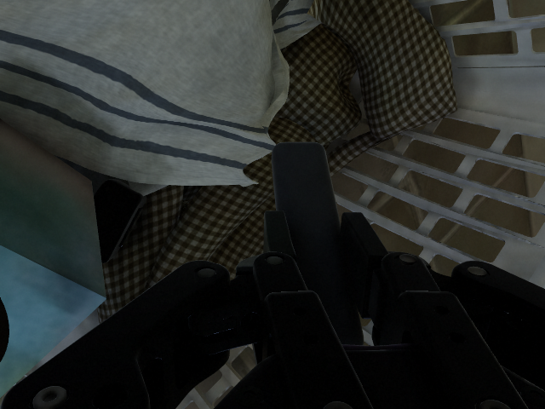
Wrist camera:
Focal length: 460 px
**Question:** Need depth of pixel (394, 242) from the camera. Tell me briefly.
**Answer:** The depth is 0.648 m.

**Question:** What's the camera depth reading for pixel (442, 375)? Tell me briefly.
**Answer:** Approximately 0.079 m.

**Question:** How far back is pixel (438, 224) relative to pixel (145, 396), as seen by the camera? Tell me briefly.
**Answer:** Pixel (438, 224) is 0.624 m farther back.

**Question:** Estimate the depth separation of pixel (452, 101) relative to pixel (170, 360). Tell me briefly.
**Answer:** That's about 0.327 m.

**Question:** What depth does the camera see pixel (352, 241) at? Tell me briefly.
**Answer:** 0.153 m.

